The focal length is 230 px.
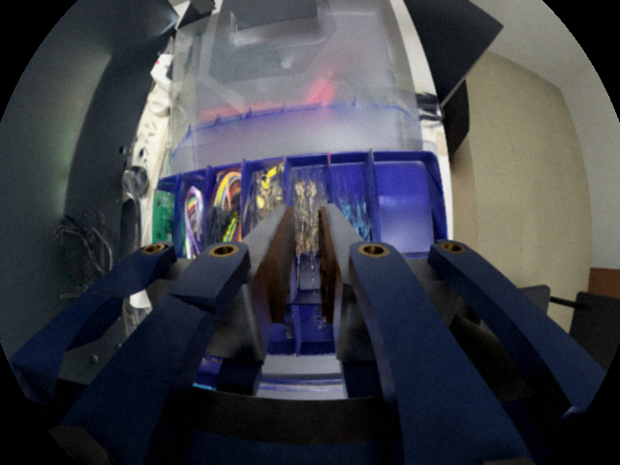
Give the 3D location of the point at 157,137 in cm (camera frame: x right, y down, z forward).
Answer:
(-22.3, -13.9, 25.8)

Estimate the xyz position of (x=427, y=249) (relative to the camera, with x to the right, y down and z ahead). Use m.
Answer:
(0.098, 0.014, 0.171)

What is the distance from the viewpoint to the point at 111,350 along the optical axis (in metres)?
0.20

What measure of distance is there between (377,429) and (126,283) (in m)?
0.04

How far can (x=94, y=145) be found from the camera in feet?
0.59

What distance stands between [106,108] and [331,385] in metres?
0.42

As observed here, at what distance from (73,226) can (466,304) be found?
987 mm

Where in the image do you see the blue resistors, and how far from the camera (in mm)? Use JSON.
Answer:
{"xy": [358, 218], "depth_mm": 174}

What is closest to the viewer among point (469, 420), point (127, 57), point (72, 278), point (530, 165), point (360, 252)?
point (469, 420)

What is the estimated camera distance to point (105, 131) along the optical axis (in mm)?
192

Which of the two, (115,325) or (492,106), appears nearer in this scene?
(115,325)

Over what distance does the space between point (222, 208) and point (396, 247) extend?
143 mm

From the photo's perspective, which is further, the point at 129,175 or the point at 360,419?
the point at 129,175

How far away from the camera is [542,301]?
504 millimetres

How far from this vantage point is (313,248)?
0.556 feet

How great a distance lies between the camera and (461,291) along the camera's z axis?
32 millimetres

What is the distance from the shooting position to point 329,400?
0.02 m

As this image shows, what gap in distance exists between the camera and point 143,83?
235 mm

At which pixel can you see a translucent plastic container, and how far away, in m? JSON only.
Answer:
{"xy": [365, 105], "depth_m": 0.206}
